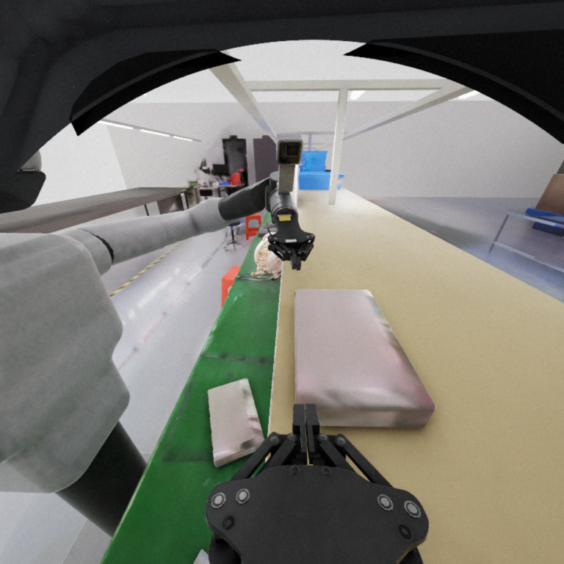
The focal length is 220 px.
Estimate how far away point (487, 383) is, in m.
0.238
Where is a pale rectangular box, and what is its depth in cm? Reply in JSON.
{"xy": [337, 374], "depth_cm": 21.4}
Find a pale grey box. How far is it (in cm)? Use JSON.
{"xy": [239, 404], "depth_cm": 60.1}
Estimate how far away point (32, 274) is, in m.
0.272
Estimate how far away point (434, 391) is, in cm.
23.0
